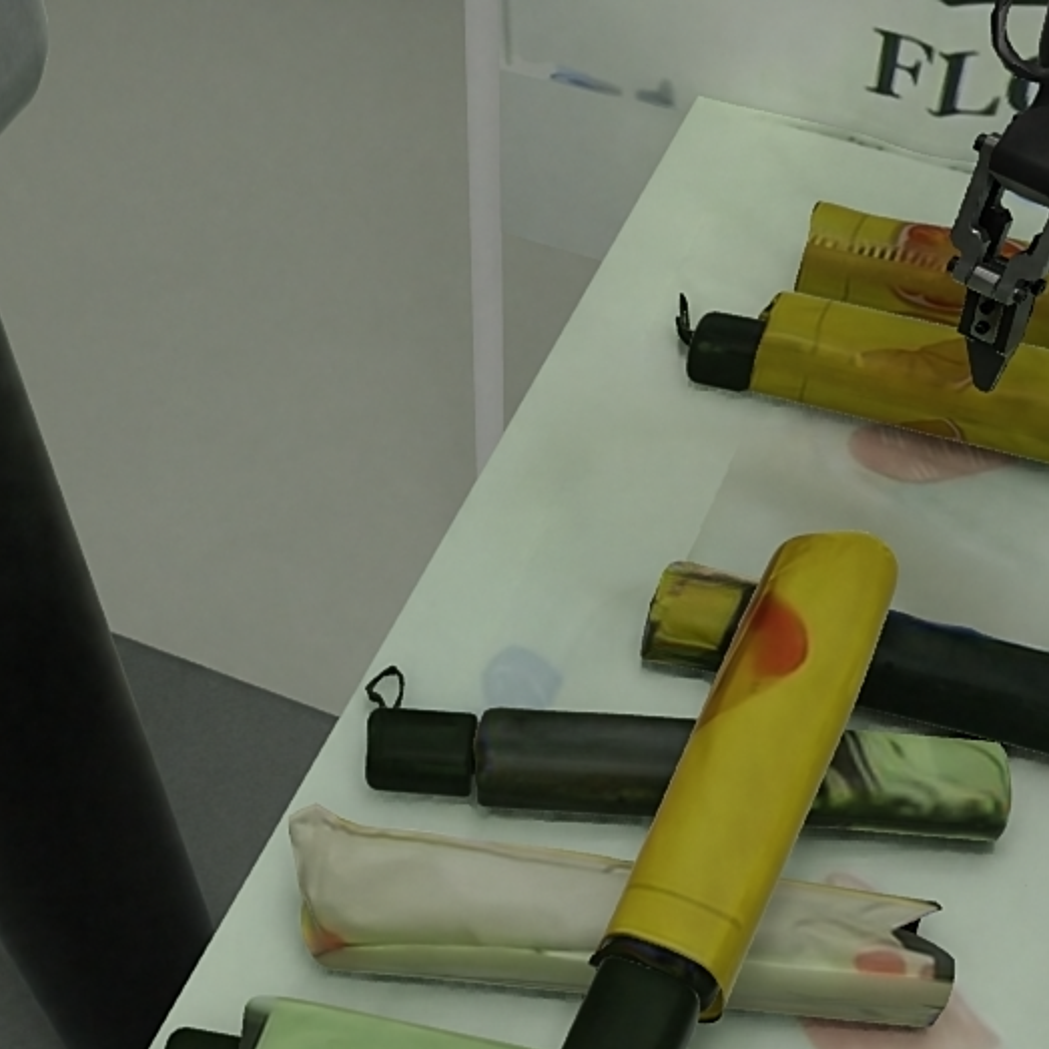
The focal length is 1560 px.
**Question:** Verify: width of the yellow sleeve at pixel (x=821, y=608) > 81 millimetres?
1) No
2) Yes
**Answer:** 1

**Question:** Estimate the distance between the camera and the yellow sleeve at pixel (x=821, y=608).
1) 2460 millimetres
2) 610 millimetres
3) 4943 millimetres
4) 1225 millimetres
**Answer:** 2

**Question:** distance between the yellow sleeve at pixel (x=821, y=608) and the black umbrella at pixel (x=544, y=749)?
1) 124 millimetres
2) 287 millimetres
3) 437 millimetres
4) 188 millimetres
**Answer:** 1

